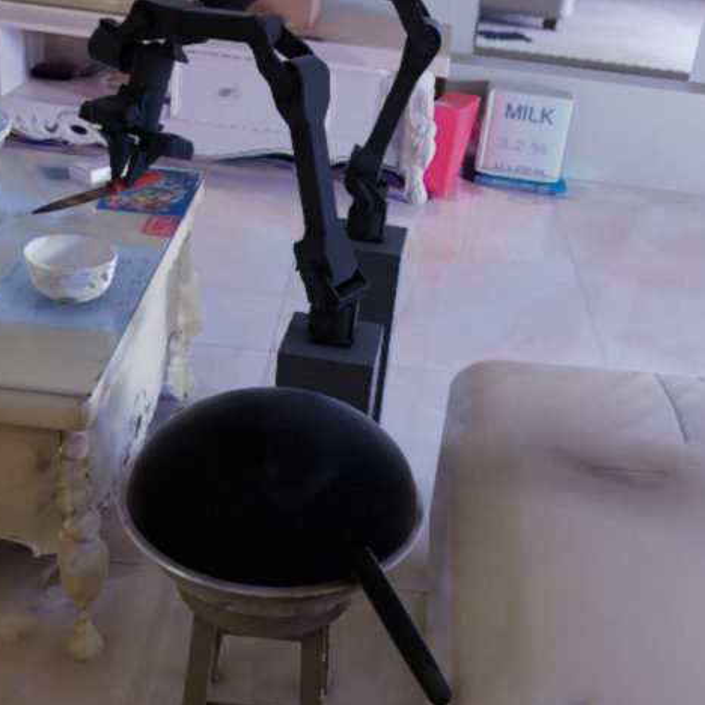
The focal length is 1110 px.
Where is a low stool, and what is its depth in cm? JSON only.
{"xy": [246, 625], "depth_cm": 131.7}
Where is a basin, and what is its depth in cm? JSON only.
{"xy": [332, 591], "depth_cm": 122.1}
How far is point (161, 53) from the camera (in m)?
1.589
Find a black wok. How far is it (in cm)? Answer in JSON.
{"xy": [243, 470], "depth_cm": 123.1}
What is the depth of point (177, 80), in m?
3.357
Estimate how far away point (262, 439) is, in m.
1.266
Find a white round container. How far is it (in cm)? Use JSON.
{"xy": [74, 258], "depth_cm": 161.9}
